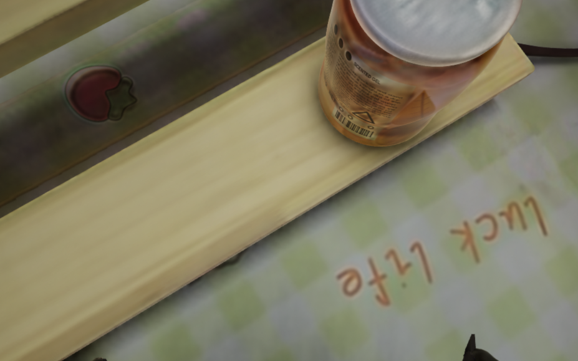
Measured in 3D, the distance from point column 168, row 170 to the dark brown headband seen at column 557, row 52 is 25.5 cm.
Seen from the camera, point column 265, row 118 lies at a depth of 21.3 cm.
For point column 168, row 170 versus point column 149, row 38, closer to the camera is point column 168, row 170.
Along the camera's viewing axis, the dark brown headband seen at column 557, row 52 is 25.5 cm out.
